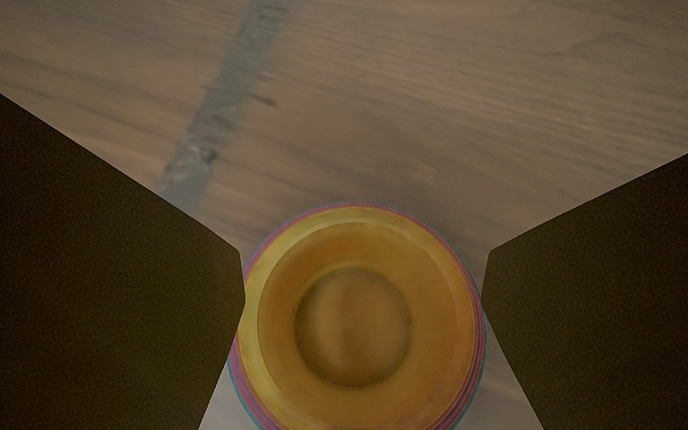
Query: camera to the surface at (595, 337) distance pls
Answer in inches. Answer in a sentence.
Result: From the viewpoint of this photo, the surface at (595, 337) is 1.8 inches away.
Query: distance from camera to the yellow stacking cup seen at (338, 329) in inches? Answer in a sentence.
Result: Relative to the camera, the yellow stacking cup seen at (338, 329) sits at a depth of 5.3 inches.
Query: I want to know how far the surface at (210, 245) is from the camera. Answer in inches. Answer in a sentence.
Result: In this image, the depth of the surface at (210, 245) is roughly 2.3 inches.
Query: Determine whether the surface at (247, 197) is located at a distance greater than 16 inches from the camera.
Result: No.
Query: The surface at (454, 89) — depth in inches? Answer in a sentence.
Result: The depth at the surface at (454, 89) is 7.5 inches.
